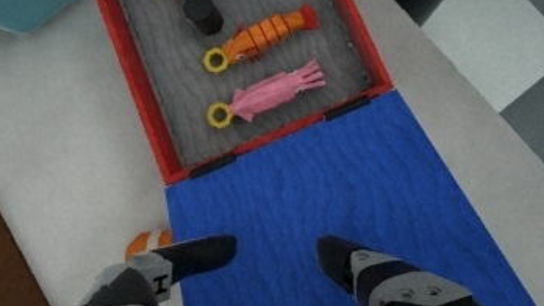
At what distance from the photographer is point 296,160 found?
22.4 cm

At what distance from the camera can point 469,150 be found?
1.004 ft

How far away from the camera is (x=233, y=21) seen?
0.271 metres

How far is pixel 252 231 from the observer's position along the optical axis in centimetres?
21.2

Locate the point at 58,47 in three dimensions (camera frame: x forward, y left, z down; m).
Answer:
(0.345, 0.161, -0.081)

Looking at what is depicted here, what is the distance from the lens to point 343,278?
14.6cm

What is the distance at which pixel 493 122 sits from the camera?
305 millimetres

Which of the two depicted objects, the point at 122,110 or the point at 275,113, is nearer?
the point at 275,113

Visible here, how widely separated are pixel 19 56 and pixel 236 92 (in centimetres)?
19.6

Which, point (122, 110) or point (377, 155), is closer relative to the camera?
point (377, 155)

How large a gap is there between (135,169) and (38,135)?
0.258 ft

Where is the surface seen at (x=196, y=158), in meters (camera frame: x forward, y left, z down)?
(0.270, 0.044, 0.002)

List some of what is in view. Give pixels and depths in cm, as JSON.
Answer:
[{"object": "prawn", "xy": [244, 42], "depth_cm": 25.2}, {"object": "squid", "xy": [266, 91], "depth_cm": 25.1}]

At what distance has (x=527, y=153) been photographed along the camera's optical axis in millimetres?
301

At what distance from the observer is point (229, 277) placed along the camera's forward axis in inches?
8.06

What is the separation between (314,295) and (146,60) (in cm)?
16.9

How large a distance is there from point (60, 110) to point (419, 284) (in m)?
0.302
